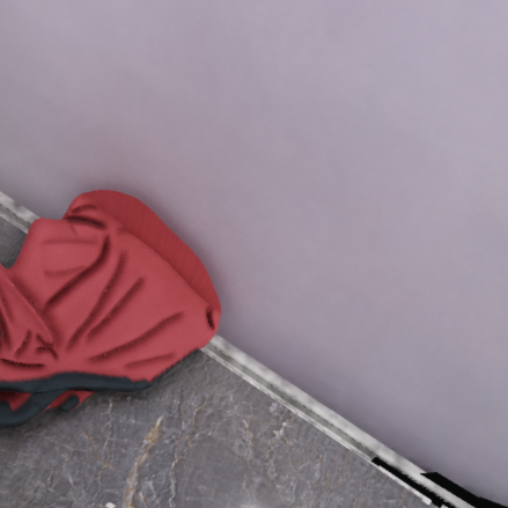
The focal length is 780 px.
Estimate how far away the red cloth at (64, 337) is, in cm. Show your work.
Physical span ~ 18.5 cm
Edges: (30, 225), (84, 399)
Span in the image = sqrt((84 - 30)**2 + (399 - 225)**2) = 182 px
Distance from the camera = focal length * physical span / span in the image = 780 * 18.5 / 182 = 79.3 cm
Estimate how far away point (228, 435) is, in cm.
74.4
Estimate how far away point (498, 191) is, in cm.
54.7
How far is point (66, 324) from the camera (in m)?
0.74
